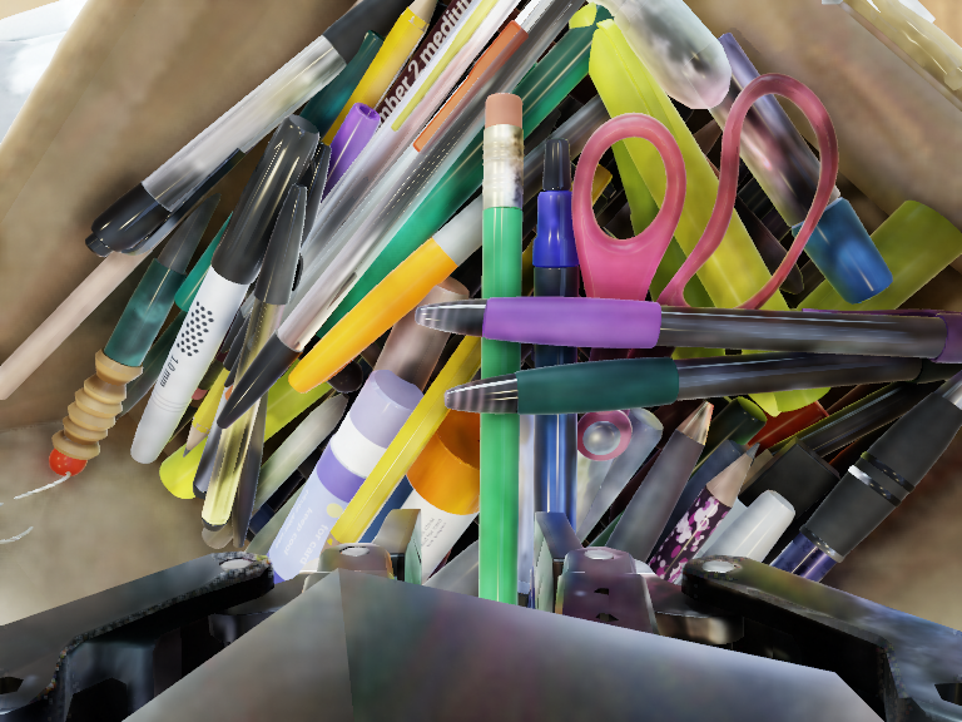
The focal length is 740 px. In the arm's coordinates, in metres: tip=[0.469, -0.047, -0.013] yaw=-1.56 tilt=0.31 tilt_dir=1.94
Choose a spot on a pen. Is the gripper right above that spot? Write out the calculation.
Pen: at (247, 123)
Spot straight below the gripper: (483, 548)
Gap right in the image ≈ -0.065 m
Gap up in the image ≈ 0.101 m
Image right, in the arm's axes = (cos(yaw), sin(yaw)) = (cos(-1.56), sin(-1.56)) = (0.011, -1.000)
Image up, in the arm's axes = (-sin(yaw), cos(yaw)) = (1.000, 0.011)
Move = gap right · image right + gap up · image up = -0.065 · (0.011, -1.000) + 0.101 · (1.000, 0.011) = (0.100, 0.066) m
Goal = tip + move = (0.469, -0.047) + (0.100, 0.066) = (0.569, 0.019) m
Length of the move = √(0.100² + 0.066²) = 0.120 m
Lined up (within 0.02 m)? 0.120 ≥ 0.02, so no
